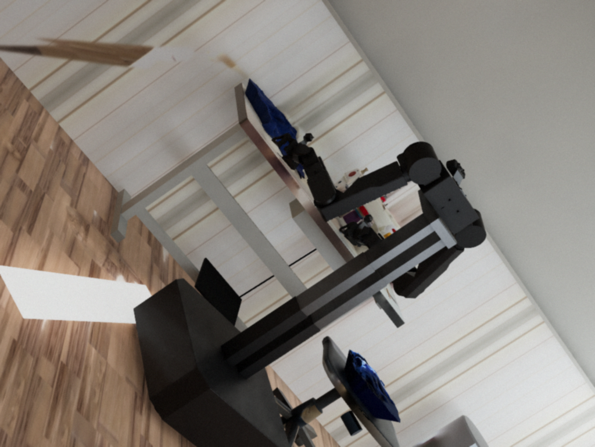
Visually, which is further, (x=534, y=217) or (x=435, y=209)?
(x=534, y=217)

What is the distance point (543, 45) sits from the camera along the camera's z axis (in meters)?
4.65

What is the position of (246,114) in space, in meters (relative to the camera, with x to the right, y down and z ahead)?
(-0.209, -0.440, 4.092)

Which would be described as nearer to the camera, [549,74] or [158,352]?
[158,352]

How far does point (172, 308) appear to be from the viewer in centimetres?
374.8

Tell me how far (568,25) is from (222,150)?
1697 mm

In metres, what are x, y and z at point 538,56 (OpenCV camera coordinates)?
(1.119, -0.774, 4.665)

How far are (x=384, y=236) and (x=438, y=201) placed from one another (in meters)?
0.82

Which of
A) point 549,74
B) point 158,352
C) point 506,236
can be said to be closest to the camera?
point 158,352

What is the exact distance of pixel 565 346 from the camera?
523.9cm

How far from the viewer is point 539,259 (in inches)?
201.02

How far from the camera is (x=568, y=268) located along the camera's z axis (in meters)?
5.14

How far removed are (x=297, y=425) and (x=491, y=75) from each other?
6.004 feet

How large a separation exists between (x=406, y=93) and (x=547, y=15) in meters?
0.73

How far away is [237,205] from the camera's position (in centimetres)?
453.5

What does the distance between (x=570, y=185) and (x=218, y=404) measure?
91.08 inches

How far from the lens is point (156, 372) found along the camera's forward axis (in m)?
3.57

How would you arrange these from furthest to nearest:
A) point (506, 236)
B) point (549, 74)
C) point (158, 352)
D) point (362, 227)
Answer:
point (506, 236), point (549, 74), point (362, 227), point (158, 352)

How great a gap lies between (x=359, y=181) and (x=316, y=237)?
2.672 feet

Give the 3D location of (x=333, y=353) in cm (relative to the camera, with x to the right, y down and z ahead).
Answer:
(15.8, 56.4, 438.9)

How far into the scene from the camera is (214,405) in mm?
3518

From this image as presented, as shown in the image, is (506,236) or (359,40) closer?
(359,40)

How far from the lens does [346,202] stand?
3.64 meters
